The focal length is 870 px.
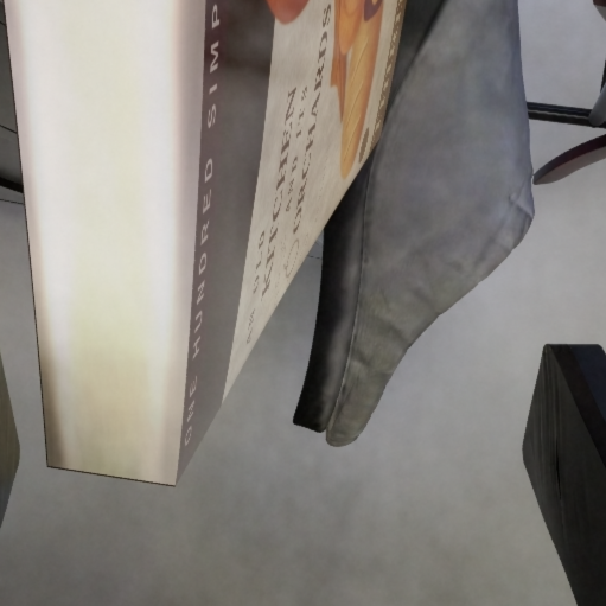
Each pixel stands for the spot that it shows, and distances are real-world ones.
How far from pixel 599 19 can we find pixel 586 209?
0.233m

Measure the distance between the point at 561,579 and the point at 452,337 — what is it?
298mm

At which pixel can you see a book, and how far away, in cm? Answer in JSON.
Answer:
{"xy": [237, 24], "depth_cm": 12.3}

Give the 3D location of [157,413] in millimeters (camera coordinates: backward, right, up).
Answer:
(-144, -24, -18)

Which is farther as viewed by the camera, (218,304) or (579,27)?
(579,27)

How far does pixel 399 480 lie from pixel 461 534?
0.305 feet

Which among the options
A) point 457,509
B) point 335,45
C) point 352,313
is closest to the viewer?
point 335,45

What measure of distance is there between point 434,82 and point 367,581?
0.818 metres

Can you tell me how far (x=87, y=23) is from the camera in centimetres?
11.3

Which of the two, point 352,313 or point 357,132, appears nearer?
point 357,132

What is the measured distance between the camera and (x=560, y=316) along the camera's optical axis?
1032mm

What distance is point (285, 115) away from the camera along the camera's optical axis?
0.541 feet

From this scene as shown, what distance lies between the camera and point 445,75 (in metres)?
0.340

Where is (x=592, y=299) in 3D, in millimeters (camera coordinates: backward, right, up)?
(-1028, 337, 4)

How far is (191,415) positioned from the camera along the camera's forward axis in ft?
0.487

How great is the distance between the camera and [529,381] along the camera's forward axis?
1032 mm

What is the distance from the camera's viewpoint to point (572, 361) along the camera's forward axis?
114mm

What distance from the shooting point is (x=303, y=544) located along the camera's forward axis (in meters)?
1.060
